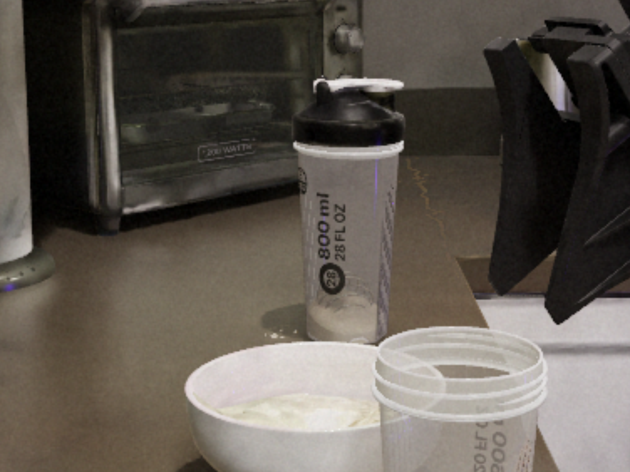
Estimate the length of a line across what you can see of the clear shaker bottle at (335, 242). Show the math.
True size ≈ 7.9 cm
Edges: (301, 243), (393, 242)
Size in pixels = √((393 − 301)² + (243 − 242)²) = 92 px
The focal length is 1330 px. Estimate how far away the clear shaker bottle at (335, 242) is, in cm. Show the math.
Distance = focal length × true size / size in pixels = 1330 × 7.9 / 92 = 114.2 cm
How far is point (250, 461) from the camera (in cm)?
77.3
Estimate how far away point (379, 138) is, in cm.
108.9
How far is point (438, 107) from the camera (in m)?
2.041
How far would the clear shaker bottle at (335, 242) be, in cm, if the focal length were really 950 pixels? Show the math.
Distance = focal length × true size / size in pixels = 950 × 7.9 / 92 = 81.6 cm
